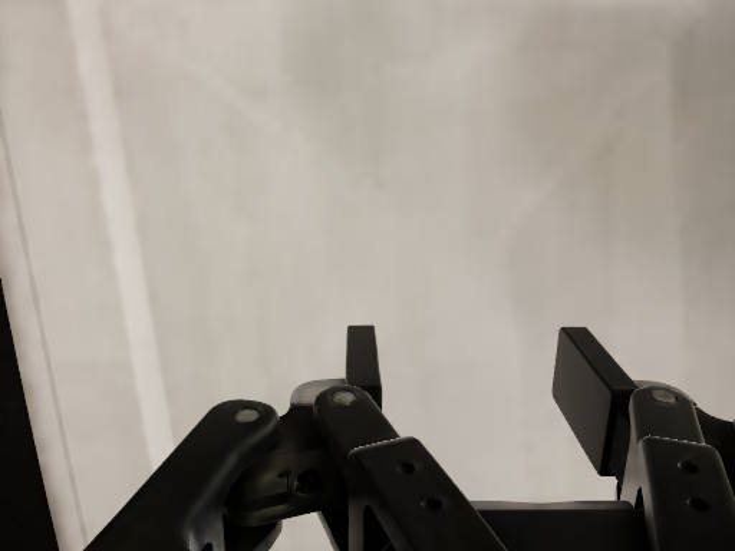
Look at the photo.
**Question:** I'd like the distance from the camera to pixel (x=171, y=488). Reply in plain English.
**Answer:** It's about 9.6 centimeters away.

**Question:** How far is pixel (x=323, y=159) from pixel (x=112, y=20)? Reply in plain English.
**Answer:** About 10.5 centimeters, straight-line.

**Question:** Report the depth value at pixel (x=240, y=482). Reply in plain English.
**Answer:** I'd say 11.5 centimeters.

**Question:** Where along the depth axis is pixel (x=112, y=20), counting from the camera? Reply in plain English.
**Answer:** About 26.4 centimeters from the camera.

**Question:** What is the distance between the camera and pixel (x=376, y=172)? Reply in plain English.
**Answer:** Roughly 28.6 centimeters.

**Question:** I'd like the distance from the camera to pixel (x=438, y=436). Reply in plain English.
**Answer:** The camera is 31.0 centimeters from pixel (x=438, y=436).

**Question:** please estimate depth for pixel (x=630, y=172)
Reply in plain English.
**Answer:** 28.7 centimeters.

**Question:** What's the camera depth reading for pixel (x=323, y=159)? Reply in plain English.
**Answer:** I'd estimate 28.4 centimeters.

